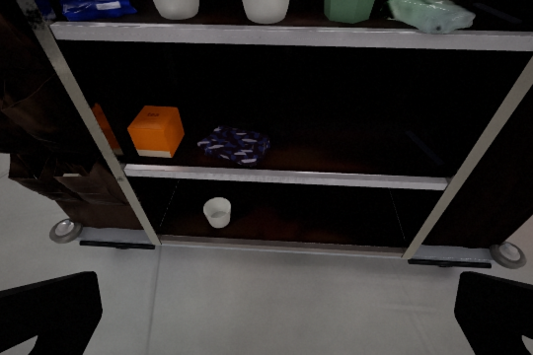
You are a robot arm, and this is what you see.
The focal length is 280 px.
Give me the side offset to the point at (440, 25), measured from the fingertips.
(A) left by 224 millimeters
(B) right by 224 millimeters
(B)
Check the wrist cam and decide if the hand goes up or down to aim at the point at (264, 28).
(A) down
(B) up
(B)
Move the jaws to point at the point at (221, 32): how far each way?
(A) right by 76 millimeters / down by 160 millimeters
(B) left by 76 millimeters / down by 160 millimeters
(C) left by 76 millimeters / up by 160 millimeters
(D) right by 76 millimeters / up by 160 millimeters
(C)
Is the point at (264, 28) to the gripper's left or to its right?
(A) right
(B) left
(B)
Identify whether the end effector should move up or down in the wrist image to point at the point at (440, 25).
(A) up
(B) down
(A)
